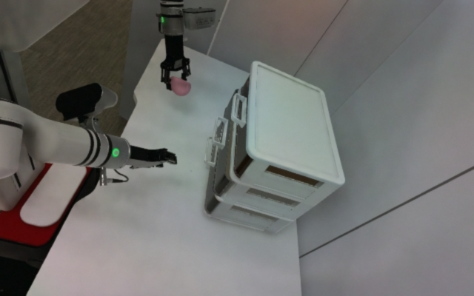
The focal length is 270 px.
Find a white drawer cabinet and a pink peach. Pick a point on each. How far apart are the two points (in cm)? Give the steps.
White drawer cabinet: at (292, 165), depth ~ 55.4 cm
Pink peach: at (176, 85), depth ~ 76.2 cm
Difference across the image ~ 35.5 cm
Depth difference = 76.2 - 55.4 = 20.8 cm
Distance = sqrt(difference across the image**2 + depth difference**2) = sqrt(35.5**2 + 20.8**2) = 41.1 cm
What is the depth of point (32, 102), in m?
1.540
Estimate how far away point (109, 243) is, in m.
0.604
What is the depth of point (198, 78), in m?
1.074
